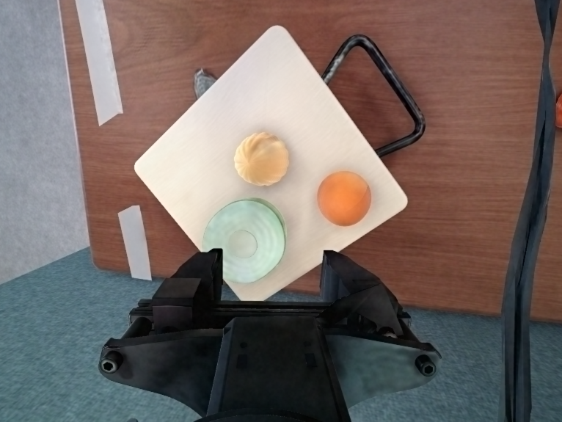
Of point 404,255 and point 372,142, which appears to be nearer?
point 372,142

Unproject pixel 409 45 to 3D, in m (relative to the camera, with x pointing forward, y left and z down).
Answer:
(0.254, -0.115, -0.149)

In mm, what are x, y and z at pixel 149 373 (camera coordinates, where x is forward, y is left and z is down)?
(80, 38, 46)

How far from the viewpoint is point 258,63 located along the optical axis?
0.603 feet

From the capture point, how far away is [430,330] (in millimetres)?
291

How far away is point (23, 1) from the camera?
0.982 m

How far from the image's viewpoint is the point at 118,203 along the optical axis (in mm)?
343

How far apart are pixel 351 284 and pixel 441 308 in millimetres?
264

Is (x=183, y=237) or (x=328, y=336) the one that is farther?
(x=183, y=237)

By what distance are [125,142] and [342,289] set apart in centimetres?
31.6

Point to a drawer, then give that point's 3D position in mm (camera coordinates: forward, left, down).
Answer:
(408,141), at (234, -106, -58)

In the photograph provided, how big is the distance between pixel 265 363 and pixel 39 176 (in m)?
1.462

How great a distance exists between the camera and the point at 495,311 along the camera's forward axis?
296 millimetres

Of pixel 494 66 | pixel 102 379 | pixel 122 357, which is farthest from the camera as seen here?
pixel 494 66

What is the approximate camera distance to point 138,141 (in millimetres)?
320

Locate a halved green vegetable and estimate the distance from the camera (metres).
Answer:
[253, 257], 0.180 metres

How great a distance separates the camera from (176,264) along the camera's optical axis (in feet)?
1.146

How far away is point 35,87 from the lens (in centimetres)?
105.2

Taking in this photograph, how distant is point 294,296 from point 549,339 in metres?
0.262
